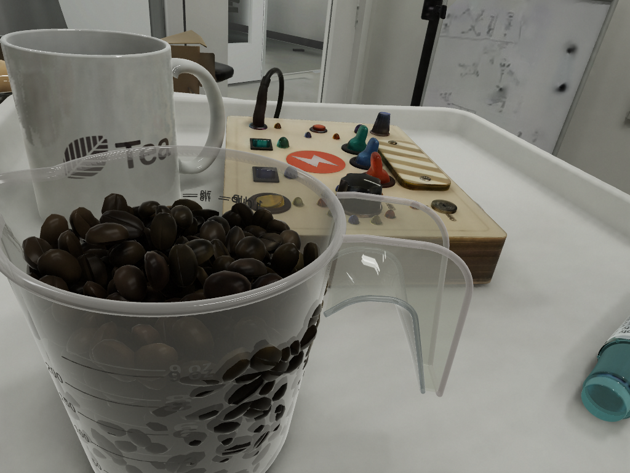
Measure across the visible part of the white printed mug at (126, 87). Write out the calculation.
Real size: about 11.0 cm
Endpoints: (14, 101), (213, 78)
Apparent size = sqrt((213 - 14)^2 + (101 - 78)^2) = 200 px
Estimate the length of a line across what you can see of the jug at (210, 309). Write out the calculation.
Real size: about 10.4 cm
Endpoints: (20, 309), (468, 309)
Apparent size = 468 - 20 = 448 px
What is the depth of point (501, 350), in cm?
20.3
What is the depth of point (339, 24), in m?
1.864
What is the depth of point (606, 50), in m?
1.516
